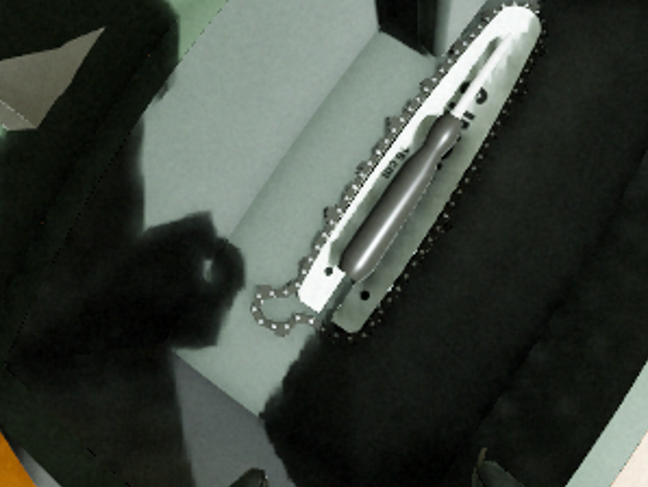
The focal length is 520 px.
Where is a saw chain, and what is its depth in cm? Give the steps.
Pixel: (468, 40)
Opposite edges: (377, 147), (455, 208)
Size in the image = √((455 − 377)² + (208 − 147)²) = 99 px
Physical size ≈ 4.6 cm
Distance = focal length × physical size ÷ size in the image = 520 × 4.6 ÷ 99 = 24.2 cm
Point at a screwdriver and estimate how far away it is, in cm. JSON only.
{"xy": [368, 244], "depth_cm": 21.8}
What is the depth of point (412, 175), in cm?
22.0
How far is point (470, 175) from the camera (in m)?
0.23
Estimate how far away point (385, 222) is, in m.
0.22
